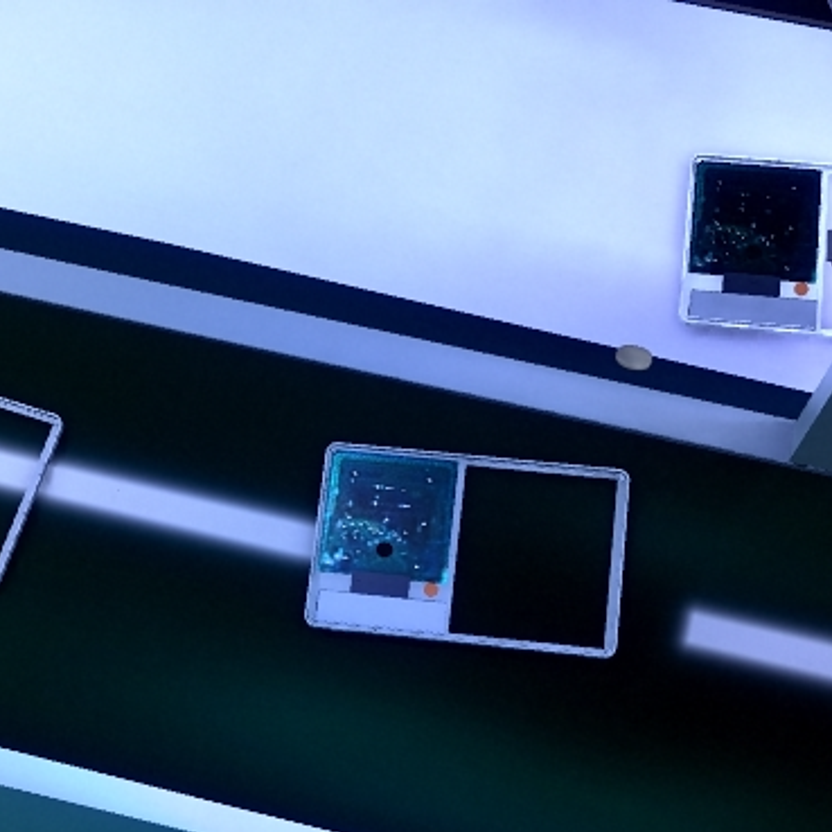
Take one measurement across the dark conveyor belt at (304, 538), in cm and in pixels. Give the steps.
Real size ≈ 40.7 cm
Edge pixels: (245, 809), (342, 370)
Size in the image = √((342 - 245)² + (809 - 370)²) = 450 px
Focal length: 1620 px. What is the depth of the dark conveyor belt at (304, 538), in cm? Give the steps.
Distance from the camera = focal length · real size / size in the image = 1620 · 40.7 / 450 = 146.5 cm
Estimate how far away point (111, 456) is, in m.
1.473
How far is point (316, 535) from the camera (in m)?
1.427
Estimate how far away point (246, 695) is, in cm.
140.4
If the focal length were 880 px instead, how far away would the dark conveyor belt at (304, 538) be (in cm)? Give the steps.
Distance from the camera = focal length · real size / size in the image = 880 · 40.7 / 450 = 79.6 cm
